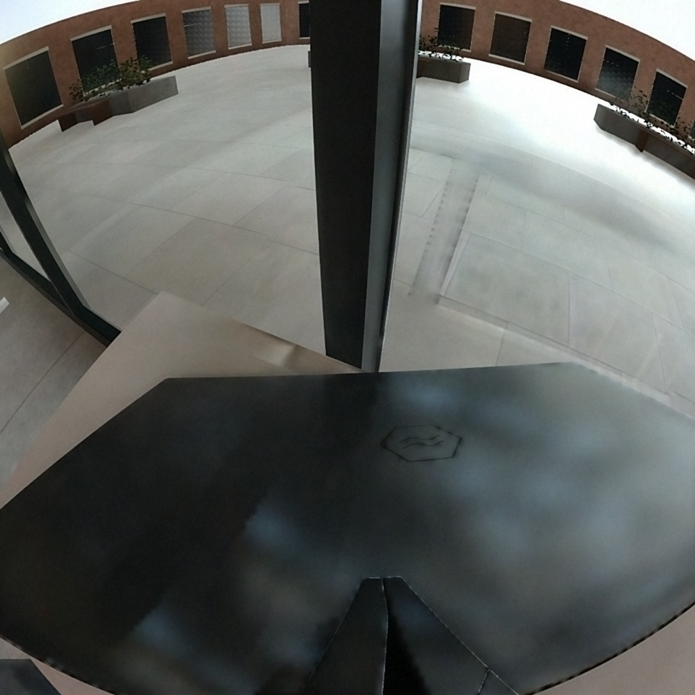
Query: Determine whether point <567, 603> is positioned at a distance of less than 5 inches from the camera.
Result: Yes.
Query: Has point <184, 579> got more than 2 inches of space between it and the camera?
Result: Yes.
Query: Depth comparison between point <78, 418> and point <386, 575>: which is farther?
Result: point <78, 418>
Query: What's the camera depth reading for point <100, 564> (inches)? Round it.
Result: 3
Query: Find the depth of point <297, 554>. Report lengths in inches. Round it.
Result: 4
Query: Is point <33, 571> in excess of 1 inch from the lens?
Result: Yes.
